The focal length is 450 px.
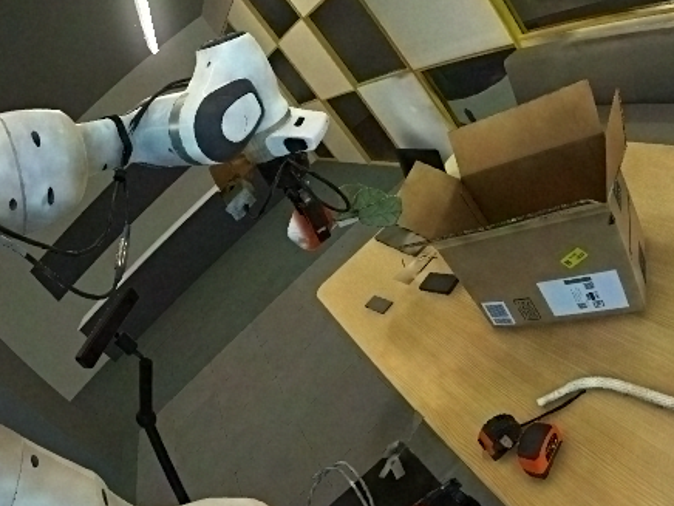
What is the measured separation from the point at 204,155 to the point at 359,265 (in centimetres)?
107.5

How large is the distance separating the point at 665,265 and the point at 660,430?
1.134 ft

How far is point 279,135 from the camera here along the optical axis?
1.874 ft

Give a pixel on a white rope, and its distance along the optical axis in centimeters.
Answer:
(622, 386), 58.8 centimeters

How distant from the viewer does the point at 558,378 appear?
70.6 cm

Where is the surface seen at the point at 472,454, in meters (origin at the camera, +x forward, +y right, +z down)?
(0.713, 0.232, 0.359)

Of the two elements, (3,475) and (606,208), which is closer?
(3,475)

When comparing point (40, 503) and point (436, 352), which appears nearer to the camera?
point (40, 503)

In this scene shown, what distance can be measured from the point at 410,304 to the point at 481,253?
1.455 feet

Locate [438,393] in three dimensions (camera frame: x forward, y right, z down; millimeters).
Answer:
(877, 205, 292)

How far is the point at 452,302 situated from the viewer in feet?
3.493

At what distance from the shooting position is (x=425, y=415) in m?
0.854

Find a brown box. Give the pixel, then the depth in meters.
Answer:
(535, 256), 0.698 meters

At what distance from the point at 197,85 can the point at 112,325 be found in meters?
0.451

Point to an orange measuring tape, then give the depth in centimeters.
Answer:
(540, 458), 56.0 centimeters

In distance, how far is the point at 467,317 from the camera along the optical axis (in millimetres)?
987

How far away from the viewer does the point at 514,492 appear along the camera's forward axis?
1.979 ft

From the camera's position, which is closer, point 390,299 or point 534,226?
point 534,226

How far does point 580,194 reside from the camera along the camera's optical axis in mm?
792

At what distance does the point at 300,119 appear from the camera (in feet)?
1.917
